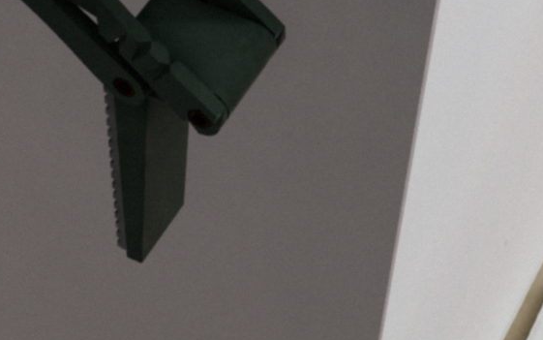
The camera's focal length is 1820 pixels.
Less than 25cm between the lens and the spot at pixel (85, 32)?

Nope.

Camera distance of the spot at pixel (140, 170) in centimetres? Roughly is fine.

45cm.

Who is nearer to the camera, the spot at pixel (527, 334) or the spot at pixel (51, 9)?

The spot at pixel (51, 9).

